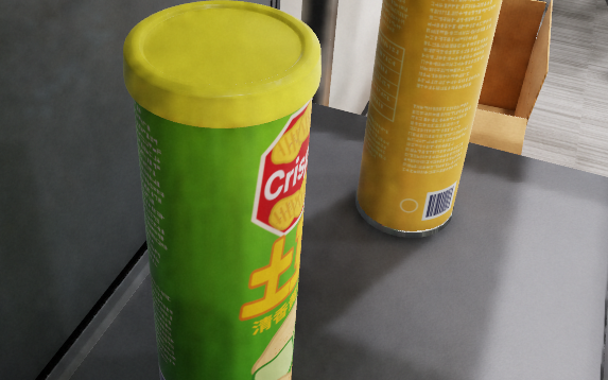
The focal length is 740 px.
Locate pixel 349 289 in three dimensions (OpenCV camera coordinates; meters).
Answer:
(0.028, 0.061, 0.465)

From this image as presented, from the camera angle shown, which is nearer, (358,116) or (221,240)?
(221,240)

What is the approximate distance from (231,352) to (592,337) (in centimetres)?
23.6

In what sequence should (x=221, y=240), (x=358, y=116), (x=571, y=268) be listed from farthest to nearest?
1. (x=358, y=116)
2. (x=571, y=268)
3. (x=221, y=240)

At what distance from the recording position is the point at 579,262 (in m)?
0.495

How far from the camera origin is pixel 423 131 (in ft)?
1.466

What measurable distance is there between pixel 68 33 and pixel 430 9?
0.621 feet

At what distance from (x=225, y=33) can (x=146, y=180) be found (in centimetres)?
6.3

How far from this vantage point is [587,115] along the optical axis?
1.640m

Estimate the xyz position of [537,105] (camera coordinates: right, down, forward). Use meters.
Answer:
(0.517, -0.188, 1.658)

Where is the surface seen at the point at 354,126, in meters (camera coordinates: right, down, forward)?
(0.041, -0.051, 0.600)

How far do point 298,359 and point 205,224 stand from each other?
0.171 metres

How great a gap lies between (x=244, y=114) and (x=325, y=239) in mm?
263

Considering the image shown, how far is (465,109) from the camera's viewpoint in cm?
44.5

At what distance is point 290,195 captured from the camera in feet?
0.933

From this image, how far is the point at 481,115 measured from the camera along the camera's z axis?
130.3 cm

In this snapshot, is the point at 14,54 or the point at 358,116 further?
the point at 358,116

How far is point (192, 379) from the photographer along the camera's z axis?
0.339m

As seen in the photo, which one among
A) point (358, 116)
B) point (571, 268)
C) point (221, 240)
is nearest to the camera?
point (221, 240)

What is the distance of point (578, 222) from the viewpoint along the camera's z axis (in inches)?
20.72

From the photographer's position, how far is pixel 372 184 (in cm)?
49.1

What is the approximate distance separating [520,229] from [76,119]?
1.021 feet
